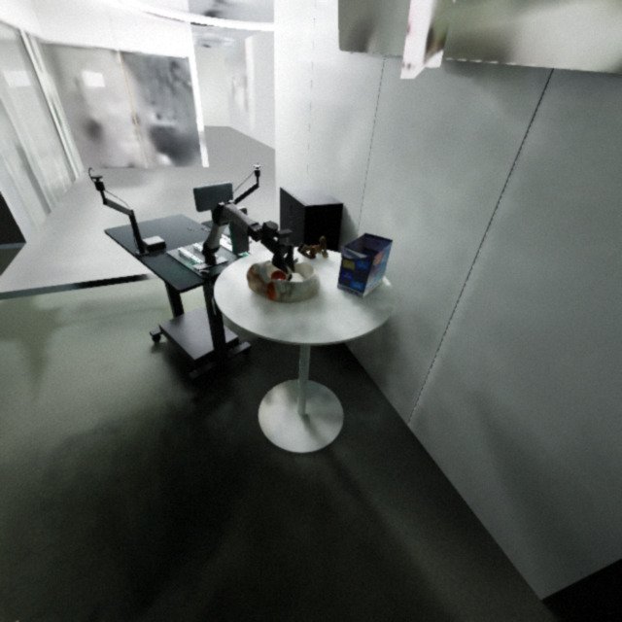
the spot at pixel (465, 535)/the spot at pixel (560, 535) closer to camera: the spot at pixel (560, 535)
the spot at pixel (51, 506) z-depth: 1.60 m
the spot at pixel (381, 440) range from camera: 2.03 m
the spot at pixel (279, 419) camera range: 2.10 m
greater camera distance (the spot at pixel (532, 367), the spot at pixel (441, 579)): the spot at pixel (441, 579)
